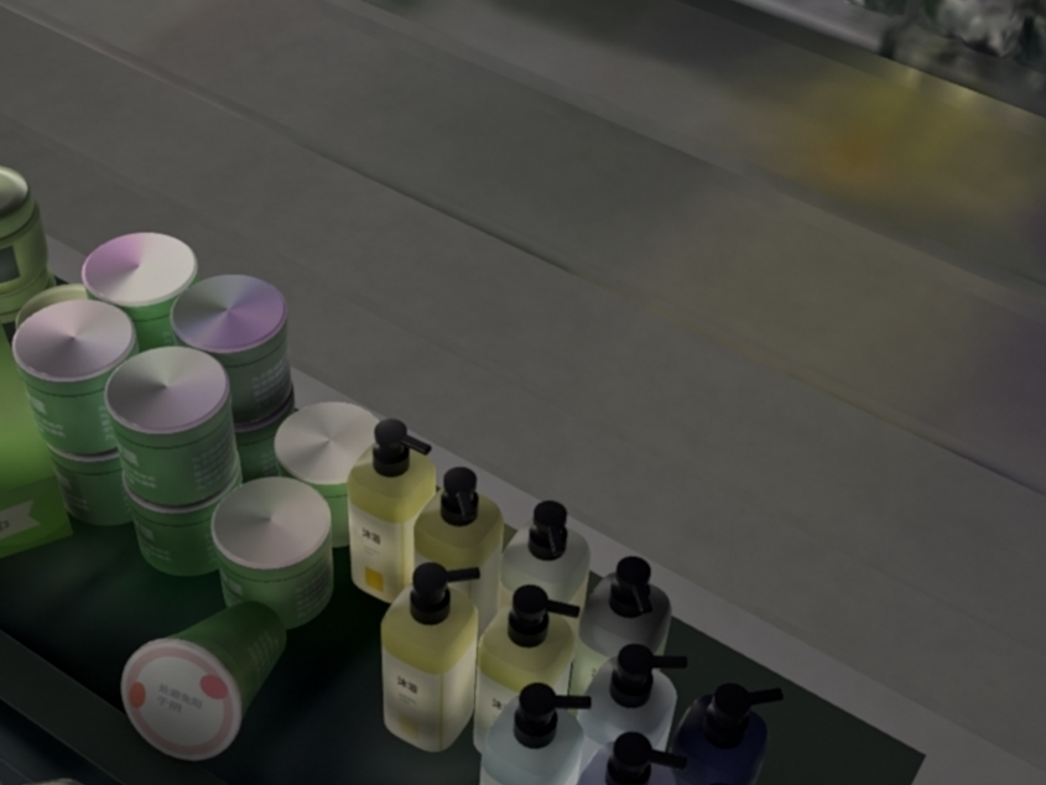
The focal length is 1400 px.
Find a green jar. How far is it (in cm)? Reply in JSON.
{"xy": [272, 528], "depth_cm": 112.7}
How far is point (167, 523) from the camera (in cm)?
114.3
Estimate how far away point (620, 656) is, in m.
0.960
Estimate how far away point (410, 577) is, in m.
1.175
